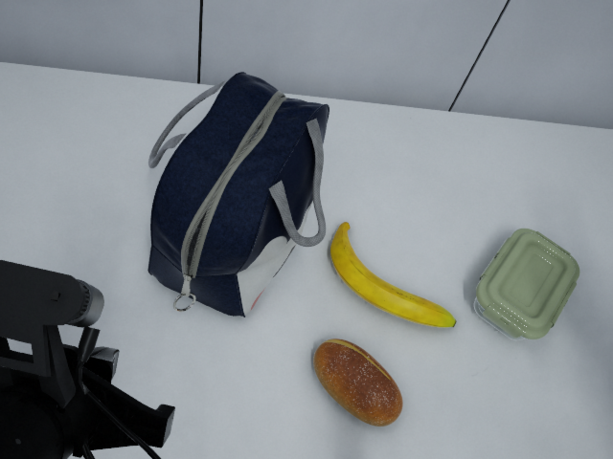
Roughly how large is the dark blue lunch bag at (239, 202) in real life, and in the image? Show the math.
Physical span ≈ 28.0 cm
Edges: (230, 315), (251, 75)
Apparent span = √((251 - 230)² + (315 - 75)²) = 241 px
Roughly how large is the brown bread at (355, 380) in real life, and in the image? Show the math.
Physical span ≈ 11.8 cm
Edges: (319, 344), (395, 420)
Apparent span = √((395 - 319)² + (420 - 344)²) = 107 px
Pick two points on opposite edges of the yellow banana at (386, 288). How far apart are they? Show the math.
Physical span ≈ 16.4 cm
Edges: (332, 241), (428, 325)
Apparent span = √((428 - 332)² + (325 - 241)²) = 128 px
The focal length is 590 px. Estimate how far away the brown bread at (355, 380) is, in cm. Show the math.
Distance from the camera = focal length · physical span / apparent span = 590 · 11.8 / 107 = 65.1 cm
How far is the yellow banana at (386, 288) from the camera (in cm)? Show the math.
Distance from the camera = focal length · physical span / apparent span = 590 · 16.4 / 128 = 75.6 cm
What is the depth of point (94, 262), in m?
0.730
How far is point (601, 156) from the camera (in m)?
0.999
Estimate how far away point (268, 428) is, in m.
0.659
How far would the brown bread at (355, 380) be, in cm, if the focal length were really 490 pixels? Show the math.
Distance from the camera = focal length · physical span / apparent span = 490 · 11.8 / 107 = 54.0 cm
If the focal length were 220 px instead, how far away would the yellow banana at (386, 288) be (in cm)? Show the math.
Distance from the camera = focal length · physical span / apparent span = 220 · 16.4 / 128 = 28.2 cm
